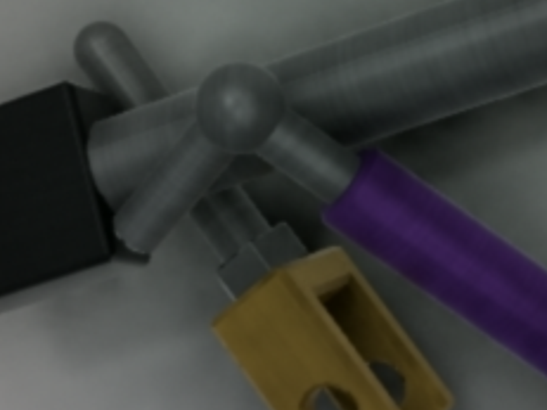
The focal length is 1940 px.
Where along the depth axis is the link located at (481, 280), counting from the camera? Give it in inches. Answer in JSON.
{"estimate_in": 8.2}

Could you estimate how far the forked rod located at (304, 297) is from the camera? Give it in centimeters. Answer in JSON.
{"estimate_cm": 21.7}

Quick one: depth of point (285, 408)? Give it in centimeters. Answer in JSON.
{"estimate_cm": 21.9}

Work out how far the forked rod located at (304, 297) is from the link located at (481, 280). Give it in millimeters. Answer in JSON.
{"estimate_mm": 21}

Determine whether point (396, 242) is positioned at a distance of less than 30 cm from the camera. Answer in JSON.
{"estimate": true}

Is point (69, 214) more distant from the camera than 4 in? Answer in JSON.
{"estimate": true}

